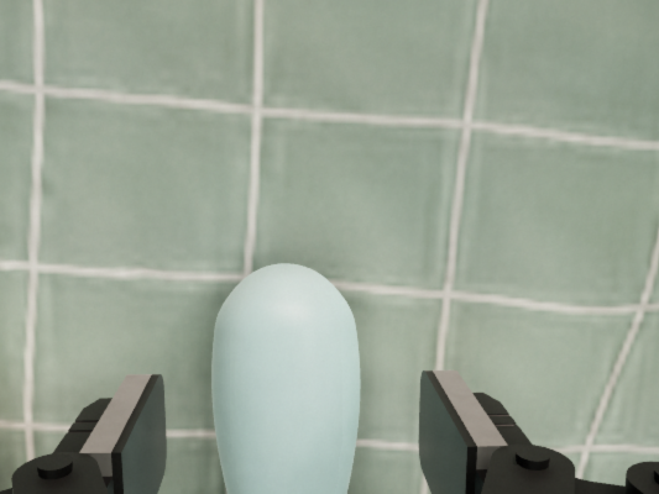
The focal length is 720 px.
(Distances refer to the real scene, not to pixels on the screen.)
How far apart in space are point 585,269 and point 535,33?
55 millimetres

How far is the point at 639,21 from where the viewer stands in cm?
16.2

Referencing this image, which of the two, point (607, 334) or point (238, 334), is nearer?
point (238, 334)

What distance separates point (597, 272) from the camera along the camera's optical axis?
0.559 ft

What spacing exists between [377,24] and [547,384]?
93 millimetres

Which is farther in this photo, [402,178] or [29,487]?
[402,178]

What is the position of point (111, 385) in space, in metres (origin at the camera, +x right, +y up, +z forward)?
(-0.051, -0.032, 0.167)

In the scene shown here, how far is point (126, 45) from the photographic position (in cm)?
15.4

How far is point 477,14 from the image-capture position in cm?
15.8

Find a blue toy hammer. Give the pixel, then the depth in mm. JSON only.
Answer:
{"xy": [272, 426], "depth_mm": 139}

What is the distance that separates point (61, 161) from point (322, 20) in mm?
65

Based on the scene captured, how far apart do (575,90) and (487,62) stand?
0.021 m

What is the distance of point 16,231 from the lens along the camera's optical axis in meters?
0.159

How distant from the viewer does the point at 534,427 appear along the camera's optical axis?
0.582ft

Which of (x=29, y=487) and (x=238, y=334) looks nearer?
(x=29, y=487)

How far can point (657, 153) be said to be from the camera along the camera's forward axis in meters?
0.167

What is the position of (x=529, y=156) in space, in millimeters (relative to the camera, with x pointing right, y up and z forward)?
(45, 21, 165)

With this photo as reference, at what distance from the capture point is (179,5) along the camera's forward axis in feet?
0.502
